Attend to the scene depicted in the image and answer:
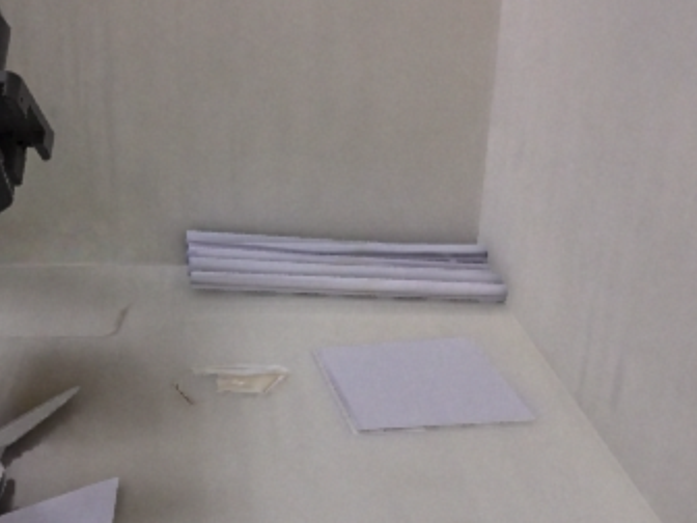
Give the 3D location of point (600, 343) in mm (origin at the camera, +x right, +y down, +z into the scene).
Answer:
(128, 42, 534)

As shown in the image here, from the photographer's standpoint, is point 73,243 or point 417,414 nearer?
point 417,414

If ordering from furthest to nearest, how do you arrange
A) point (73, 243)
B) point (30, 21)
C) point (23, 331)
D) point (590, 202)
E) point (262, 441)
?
point (73, 243), point (30, 21), point (23, 331), point (590, 202), point (262, 441)

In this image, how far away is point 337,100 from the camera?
2.319 feet

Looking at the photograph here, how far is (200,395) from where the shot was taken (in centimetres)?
55.6

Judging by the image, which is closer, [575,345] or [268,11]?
[575,345]

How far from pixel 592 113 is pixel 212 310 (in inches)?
10.40

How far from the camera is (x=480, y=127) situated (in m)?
0.727

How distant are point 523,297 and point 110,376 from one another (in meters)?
0.259

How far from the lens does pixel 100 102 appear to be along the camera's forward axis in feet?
2.253

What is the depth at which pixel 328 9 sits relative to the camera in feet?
2.247

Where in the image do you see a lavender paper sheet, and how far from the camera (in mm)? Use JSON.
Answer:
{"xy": [409, 380], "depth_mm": 579}

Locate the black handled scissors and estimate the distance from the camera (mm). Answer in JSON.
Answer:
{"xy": [23, 424], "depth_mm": 502}

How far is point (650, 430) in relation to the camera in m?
0.476

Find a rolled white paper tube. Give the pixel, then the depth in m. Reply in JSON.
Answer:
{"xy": [480, 254], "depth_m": 0.731}

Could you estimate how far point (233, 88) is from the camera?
0.695m

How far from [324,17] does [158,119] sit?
0.128 metres

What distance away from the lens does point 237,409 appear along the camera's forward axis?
0.543 meters

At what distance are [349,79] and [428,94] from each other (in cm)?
5.5

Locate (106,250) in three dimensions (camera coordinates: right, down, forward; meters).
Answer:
(-0.169, -0.008, 0.723)
